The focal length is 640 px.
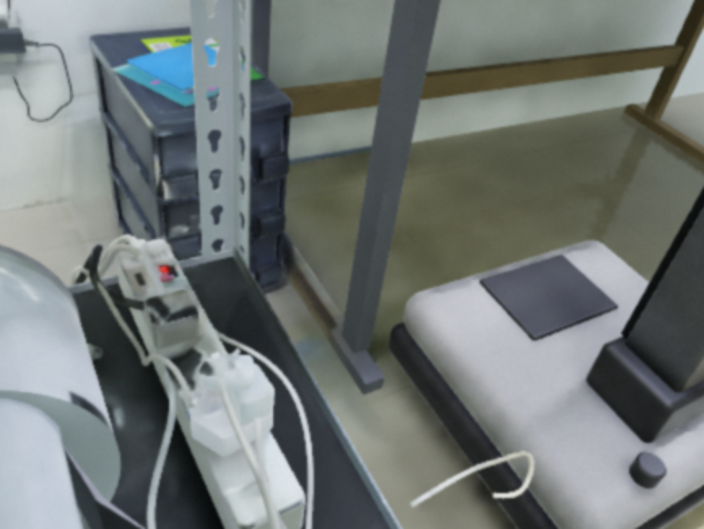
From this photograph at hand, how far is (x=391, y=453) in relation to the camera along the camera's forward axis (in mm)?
1057

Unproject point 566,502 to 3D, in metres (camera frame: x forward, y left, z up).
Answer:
(0.820, -0.279, -0.308)

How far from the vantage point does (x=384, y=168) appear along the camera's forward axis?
91.5 centimetres

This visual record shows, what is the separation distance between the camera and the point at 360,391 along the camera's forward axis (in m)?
1.145

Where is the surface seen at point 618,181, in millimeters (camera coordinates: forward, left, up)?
(1820, -780, 242)

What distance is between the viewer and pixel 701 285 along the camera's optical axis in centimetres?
77.1

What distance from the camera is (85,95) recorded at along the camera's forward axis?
4.313 feet

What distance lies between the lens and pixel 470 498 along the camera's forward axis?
3.315 ft

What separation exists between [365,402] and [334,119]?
81.5cm

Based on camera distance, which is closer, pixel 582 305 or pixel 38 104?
pixel 582 305

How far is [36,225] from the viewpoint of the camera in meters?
1.378

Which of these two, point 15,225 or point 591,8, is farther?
point 591,8

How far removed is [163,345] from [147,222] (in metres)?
0.774

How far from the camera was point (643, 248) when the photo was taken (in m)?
1.582

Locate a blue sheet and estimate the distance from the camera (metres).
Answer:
[168,67], 1.081 metres

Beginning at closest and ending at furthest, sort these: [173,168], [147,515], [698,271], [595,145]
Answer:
[147,515] < [698,271] < [173,168] < [595,145]

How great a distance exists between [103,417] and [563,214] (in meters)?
1.502

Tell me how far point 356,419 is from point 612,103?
163.8 cm
